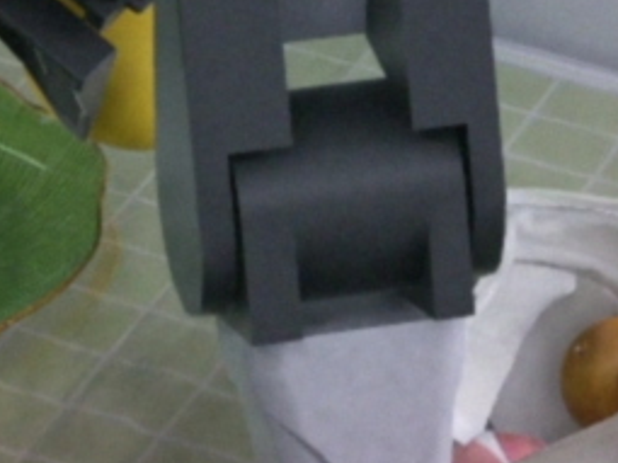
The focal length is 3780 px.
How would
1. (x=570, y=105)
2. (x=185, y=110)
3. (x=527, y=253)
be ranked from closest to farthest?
(x=185, y=110) → (x=527, y=253) → (x=570, y=105)

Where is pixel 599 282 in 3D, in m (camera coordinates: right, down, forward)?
(0.115, 0.020, 1.493)

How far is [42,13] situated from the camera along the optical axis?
1.392m

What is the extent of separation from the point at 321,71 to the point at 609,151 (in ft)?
0.477

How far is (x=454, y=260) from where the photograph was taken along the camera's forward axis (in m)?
1.079

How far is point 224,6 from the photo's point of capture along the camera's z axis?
3.452 feet

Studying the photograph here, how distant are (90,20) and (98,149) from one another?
0.277 m

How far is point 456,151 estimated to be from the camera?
3.532ft

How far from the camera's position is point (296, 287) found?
1.070 metres

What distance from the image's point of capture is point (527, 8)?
179.2 centimetres

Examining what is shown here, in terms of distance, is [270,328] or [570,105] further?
[570,105]

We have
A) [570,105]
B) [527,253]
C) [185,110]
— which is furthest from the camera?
[570,105]

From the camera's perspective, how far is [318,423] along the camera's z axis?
3.548 ft

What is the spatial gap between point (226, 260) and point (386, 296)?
0.233 ft

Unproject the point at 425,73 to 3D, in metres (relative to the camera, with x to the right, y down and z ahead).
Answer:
(0.033, -0.045, 1.068)

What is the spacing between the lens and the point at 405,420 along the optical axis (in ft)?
3.568

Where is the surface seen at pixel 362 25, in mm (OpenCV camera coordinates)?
(16, -60, 1108)

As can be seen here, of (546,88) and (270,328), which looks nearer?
(270,328)

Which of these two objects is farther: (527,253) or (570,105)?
(570,105)

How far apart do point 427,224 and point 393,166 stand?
0.019 meters

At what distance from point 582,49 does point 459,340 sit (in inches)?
28.22

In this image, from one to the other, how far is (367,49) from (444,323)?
2.367ft

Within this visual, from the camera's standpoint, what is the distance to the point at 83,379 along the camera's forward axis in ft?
5.222
